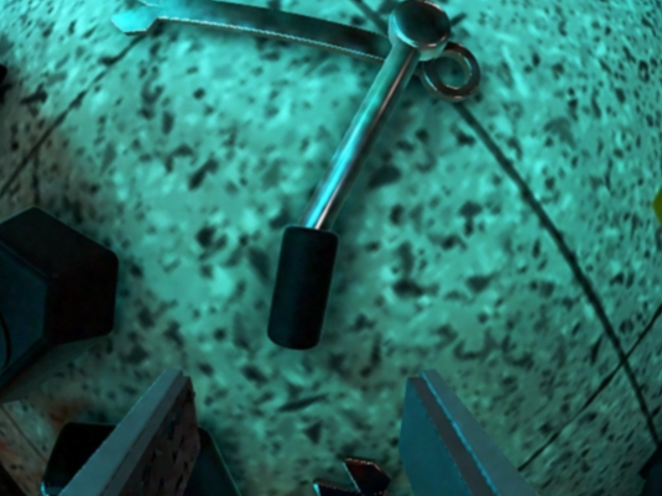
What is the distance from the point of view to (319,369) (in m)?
0.160

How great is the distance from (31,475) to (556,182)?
355 mm

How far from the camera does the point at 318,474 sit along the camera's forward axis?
165 millimetres

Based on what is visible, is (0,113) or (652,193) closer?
(0,113)

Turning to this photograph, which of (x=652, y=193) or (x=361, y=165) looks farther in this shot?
(x=652, y=193)

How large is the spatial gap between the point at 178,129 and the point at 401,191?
0.100m

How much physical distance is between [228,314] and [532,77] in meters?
0.183

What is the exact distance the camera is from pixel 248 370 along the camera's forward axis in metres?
0.159

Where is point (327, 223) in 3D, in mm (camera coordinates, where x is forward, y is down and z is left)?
(139, -9, 1)

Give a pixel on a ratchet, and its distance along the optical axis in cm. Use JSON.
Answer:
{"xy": [408, 36], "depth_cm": 13.0}

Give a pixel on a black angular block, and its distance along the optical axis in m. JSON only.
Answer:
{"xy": [22, 308], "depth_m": 0.109}

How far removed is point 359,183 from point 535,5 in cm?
14.1

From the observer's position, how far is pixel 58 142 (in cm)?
14.5

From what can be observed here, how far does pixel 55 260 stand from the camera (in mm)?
117

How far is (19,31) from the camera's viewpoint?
136 mm

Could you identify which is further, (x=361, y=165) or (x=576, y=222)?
(x=576, y=222)

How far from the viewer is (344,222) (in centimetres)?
15.5

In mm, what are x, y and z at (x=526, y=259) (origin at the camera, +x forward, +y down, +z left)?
(161, 7, -92)

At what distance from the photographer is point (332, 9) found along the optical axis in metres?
0.147
